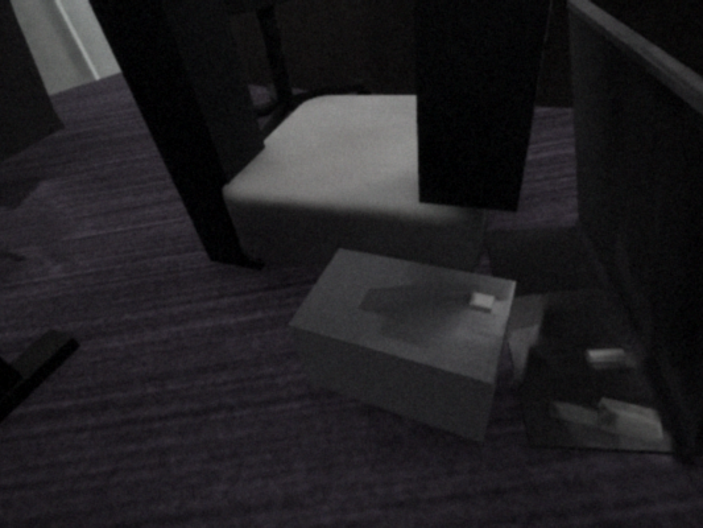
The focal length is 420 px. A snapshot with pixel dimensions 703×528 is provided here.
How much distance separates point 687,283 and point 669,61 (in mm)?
220

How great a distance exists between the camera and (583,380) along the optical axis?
24.80 inches

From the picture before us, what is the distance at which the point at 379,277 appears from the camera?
0.644 meters

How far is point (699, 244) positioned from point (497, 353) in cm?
22.6

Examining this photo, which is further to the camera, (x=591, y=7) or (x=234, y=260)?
(x=234, y=260)

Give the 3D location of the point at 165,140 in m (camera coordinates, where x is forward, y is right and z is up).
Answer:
(0.759, -0.342, 0.226)

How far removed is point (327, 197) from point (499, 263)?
1.223 feet

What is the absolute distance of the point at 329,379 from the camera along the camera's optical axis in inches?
25.84

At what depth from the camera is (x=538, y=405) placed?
61.0 centimetres

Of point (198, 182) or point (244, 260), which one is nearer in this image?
point (198, 182)

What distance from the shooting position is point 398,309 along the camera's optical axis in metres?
0.592

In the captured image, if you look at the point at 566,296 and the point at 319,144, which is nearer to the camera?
the point at 566,296

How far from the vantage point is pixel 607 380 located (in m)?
0.626

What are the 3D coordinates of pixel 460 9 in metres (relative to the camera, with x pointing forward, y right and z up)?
(0.460, 0.118, 0.276)

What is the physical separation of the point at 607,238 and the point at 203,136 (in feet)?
2.285

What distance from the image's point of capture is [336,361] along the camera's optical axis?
23.89 inches

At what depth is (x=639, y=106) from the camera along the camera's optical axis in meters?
0.464
